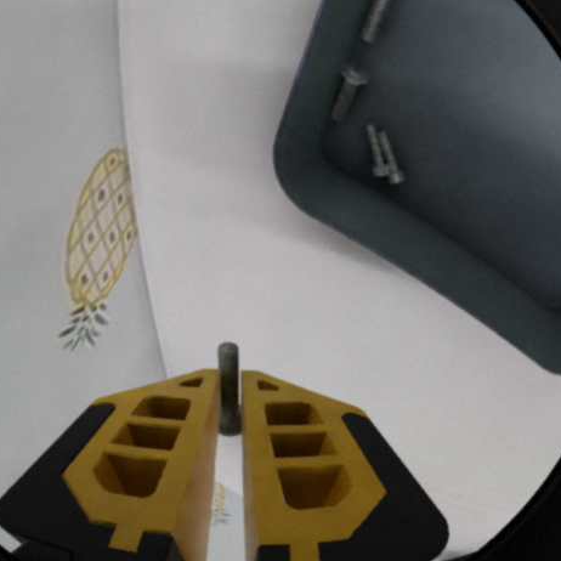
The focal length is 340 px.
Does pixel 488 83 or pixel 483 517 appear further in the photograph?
pixel 483 517

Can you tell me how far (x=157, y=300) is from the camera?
1.026 feet

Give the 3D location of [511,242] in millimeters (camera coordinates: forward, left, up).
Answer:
(144, -115, 18)

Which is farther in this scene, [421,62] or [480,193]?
[480,193]

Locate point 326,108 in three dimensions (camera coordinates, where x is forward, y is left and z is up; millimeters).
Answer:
(144, -22, 78)

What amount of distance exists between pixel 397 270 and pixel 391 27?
0.409 feet

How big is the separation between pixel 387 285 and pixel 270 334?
0.11 m

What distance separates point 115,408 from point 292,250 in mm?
161

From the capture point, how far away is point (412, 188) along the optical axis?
0.509 ft

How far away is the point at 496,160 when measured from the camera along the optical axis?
0.13 meters

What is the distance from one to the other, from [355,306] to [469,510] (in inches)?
12.30

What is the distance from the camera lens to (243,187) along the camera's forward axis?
200 millimetres

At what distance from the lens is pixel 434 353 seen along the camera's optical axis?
20.5cm

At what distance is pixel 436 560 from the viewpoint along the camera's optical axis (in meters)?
0.43

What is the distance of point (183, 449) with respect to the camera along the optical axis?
0.05m

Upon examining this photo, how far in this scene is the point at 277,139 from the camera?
0.419 ft

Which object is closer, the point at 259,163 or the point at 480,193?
the point at 480,193
